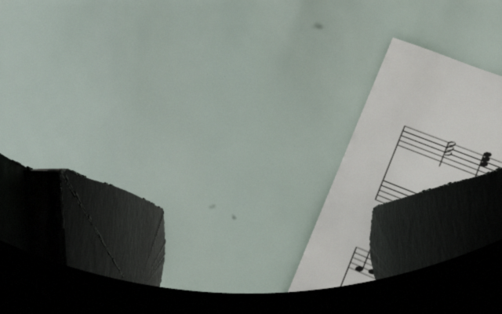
Along the approach vector, what's the offset from the TCP to the spot at <241, 241> (metres)? No need to be exact.
0.05 meters
Straight-line distance, gripper fingertips to the spot at <380, 70> (metres)? No need to be exact.
0.10 meters
Tell me how much farther the gripper must advance to line up with the spot at <263, 271>. Report lengths in metres. No need to be exact.
0.04 meters
Can you confirm the jaws are lined up with the spot at <241, 241> to within 0.04 meters? (yes/no)
No
